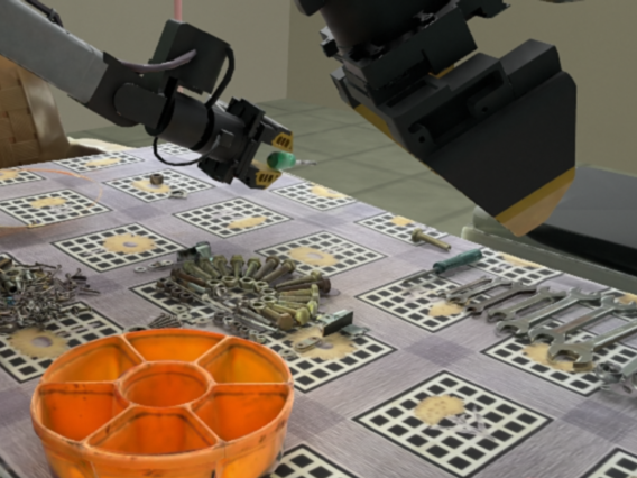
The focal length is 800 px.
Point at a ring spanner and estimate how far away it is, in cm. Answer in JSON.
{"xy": [625, 373], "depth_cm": 75.8}
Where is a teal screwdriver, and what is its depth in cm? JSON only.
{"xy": [476, 253], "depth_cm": 102.2}
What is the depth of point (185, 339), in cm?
71.1
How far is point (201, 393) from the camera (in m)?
0.648
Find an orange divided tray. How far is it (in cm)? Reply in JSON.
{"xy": [130, 444], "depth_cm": 58.9}
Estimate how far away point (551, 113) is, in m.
0.294
